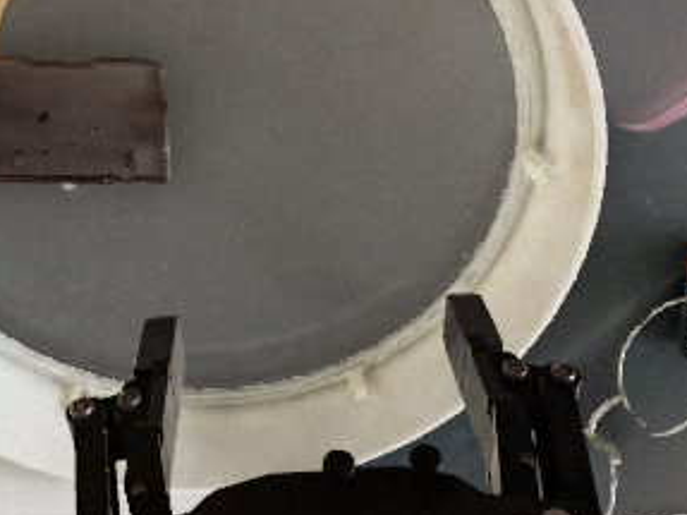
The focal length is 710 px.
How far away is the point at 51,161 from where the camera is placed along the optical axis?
20.0 centimetres

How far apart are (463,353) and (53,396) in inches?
6.33

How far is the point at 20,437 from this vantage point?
239 millimetres

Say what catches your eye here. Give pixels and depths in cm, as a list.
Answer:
- dark plastic cover (123, 111): 19.4 cm
- wire rimmed eyeglasses (666, 346): 26.7 cm

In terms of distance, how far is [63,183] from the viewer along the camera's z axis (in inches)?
7.97

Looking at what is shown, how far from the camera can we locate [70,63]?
182 millimetres

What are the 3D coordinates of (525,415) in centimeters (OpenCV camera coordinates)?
(3.6, 3.1, 15.1)

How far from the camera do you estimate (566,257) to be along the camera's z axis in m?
0.21

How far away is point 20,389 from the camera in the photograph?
25.0 cm

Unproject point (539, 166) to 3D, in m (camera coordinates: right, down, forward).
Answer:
(0.059, -0.029, 0.218)

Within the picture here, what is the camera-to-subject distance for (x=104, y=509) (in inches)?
5.25

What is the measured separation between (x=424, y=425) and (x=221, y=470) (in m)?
0.07

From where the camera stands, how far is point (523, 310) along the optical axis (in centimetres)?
23.2
